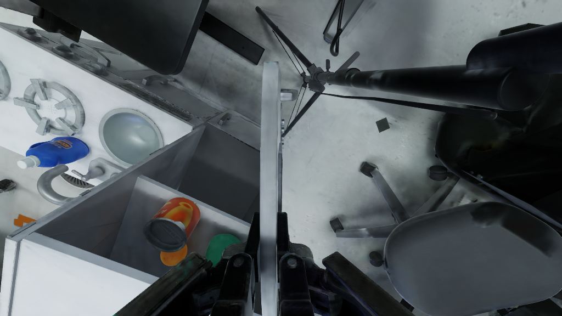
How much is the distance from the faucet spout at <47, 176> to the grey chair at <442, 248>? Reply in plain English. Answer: The real-world distance between the faucet spout at <47, 176> and the grey chair at <442, 248> is approximately 1.019 metres.
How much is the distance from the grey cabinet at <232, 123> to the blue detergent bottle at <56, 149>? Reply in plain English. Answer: The real-world distance between the grey cabinet at <232, 123> and the blue detergent bottle at <56, 149> is approximately 0.443 metres.
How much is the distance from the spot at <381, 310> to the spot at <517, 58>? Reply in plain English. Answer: The real-world distance between the spot at <381, 310> and the spot at <517, 58> is approximately 0.098 metres.
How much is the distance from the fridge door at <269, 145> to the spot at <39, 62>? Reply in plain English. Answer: The real-world distance between the fridge door at <269, 145> and the spot at <39, 62> is approximately 0.692 metres.
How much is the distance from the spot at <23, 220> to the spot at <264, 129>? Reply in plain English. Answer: The real-world distance between the spot at <23, 220> and the spot at <264, 129> is approximately 1.857 metres.
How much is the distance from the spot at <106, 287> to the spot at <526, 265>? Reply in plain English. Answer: The real-world distance between the spot at <106, 287> and the spot at <526, 265> is approximately 1.062 metres.
